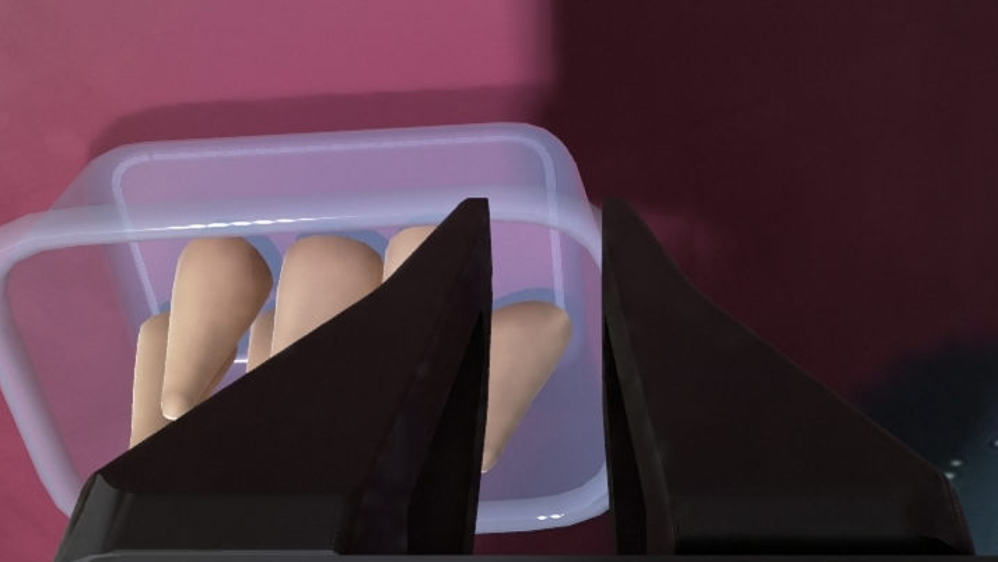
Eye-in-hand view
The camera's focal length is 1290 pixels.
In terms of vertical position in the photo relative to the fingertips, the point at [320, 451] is further down.
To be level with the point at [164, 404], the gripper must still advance 3.0 centimetres.
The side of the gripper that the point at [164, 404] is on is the left.
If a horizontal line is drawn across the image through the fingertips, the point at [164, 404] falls below it.
